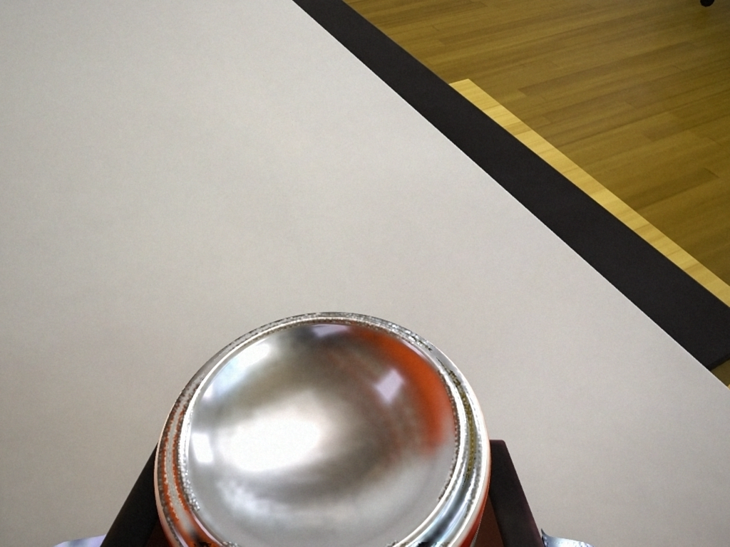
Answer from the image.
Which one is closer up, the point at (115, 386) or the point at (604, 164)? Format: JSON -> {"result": "point at (115, 386)"}
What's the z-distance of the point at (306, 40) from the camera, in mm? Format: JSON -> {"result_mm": 498}
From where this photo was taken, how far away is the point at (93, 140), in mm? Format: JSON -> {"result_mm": 395}
